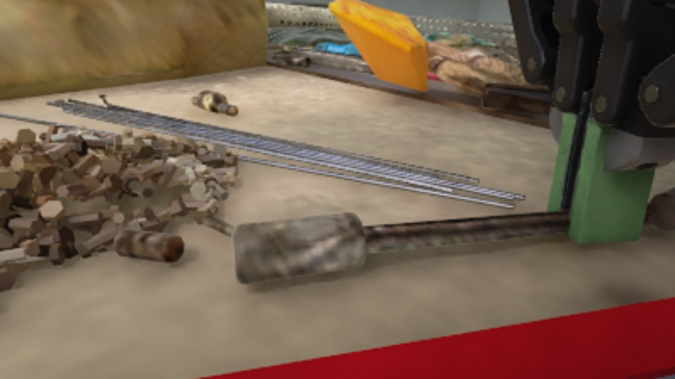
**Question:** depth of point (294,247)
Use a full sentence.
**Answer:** As far as I can tell, point (294,247) is 127 mm from the camera.

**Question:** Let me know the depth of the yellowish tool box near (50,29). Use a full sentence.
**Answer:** The camera depth at the yellowish tool box near (50,29) is 339 mm.

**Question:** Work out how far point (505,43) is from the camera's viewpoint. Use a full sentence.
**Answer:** The depth of point (505,43) is 620 mm.

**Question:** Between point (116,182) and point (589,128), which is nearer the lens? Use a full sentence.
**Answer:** When point (589,128) and point (116,182) are compared by distance to the camera, the closer is point (589,128).

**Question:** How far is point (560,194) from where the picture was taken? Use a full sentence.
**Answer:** The depth of point (560,194) is 149 mm.

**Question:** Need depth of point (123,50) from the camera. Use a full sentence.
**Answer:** Point (123,50) lies at roughly 377 mm from the camera.

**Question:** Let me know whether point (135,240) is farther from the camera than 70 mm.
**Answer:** yep

